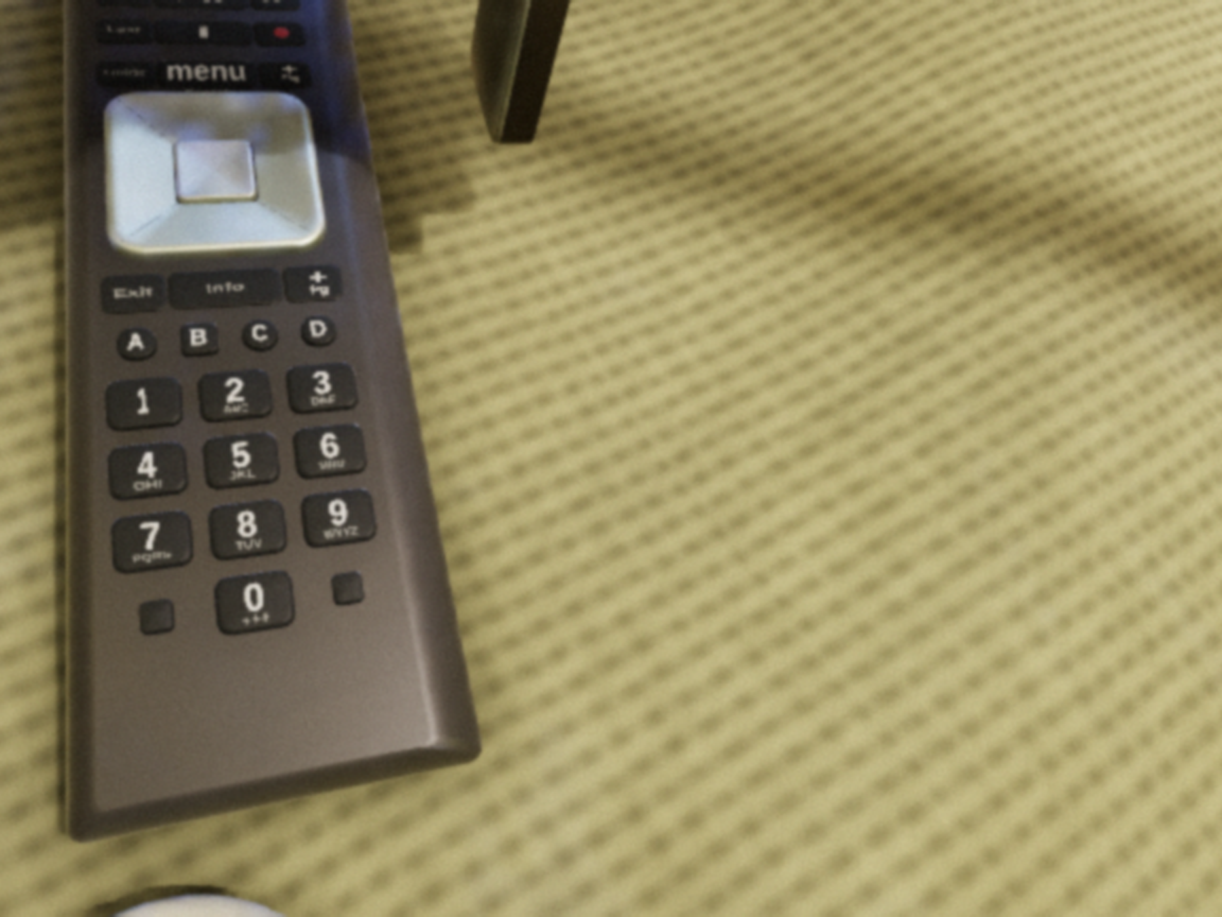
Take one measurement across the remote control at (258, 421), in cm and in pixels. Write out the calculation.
Actual size ~ 5.2 cm
Opposite edges: (66, 422), (419, 421)
Size in the image = sqrt((419 - 66)**2 + (422 - 421)**2) = 353 px
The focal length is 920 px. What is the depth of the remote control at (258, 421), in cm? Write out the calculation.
Distance from the camera = focal length * actual size / size in the image = 920 * 5.2 / 353 = 13.6 cm
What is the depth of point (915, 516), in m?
0.17
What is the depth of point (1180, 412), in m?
0.19
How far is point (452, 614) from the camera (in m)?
0.14
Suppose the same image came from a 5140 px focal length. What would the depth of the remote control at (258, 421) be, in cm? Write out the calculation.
Distance from the camera = focal length * actual size / size in the image = 5140 * 5.2 / 353 = 75.7 cm
